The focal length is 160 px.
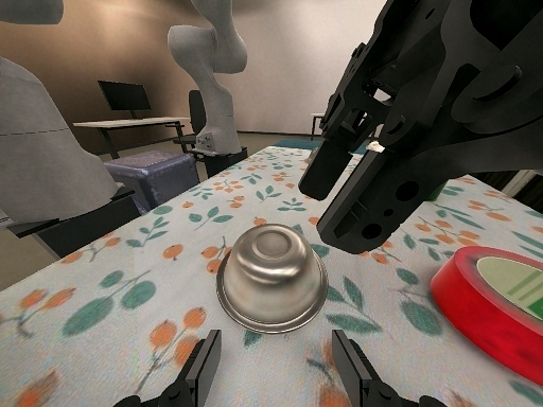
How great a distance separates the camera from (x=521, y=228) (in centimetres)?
26.4

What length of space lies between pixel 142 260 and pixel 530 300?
1.396 feet

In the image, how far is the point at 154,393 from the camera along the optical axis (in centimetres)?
11.5

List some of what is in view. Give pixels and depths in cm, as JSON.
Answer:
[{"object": "steel bowl", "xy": [274, 259], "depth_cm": 15.9}]

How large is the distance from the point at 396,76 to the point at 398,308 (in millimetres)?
198

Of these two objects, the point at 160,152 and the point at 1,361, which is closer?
the point at 1,361

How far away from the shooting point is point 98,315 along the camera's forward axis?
0.515 feet

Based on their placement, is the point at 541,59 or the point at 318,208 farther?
the point at 318,208

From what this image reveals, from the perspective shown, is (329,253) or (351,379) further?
(329,253)

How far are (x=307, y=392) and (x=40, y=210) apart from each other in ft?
1.52

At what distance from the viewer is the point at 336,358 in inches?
4.29

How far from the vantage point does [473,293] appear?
134 mm

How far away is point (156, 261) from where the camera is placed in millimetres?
212

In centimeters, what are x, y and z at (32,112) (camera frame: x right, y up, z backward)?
(-36.1, 13.7, -24.3)

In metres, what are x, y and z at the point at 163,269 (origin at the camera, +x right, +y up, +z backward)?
(-0.134, -0.083, -0.201)

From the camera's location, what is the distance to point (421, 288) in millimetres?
178

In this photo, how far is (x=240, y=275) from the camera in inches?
6.04

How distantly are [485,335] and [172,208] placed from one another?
1.402 feet
